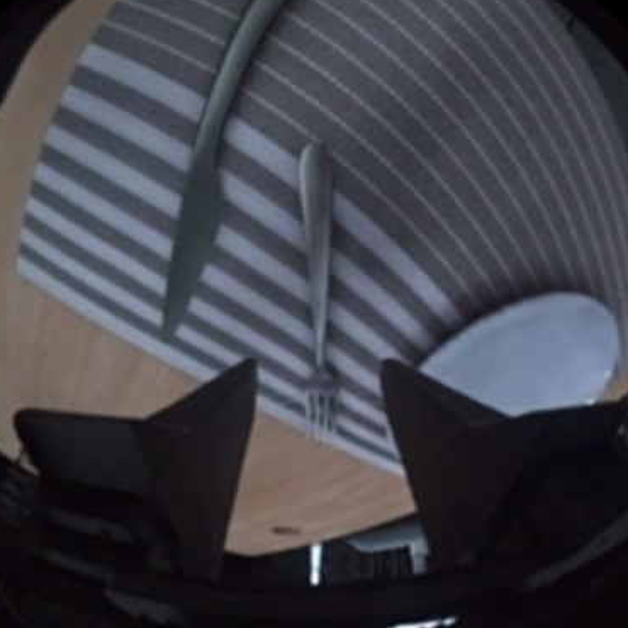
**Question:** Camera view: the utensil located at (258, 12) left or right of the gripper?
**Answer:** left

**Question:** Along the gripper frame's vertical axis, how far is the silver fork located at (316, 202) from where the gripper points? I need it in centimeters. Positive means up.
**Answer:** 5.9

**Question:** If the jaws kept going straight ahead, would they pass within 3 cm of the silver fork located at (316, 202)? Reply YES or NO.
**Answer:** NO

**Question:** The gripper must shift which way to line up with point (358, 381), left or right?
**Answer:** right

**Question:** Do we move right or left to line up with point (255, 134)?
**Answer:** left

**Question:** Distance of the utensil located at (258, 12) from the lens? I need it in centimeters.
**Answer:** 6.6

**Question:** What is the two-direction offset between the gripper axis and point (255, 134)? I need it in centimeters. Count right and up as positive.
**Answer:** (-2.5, 9.0)

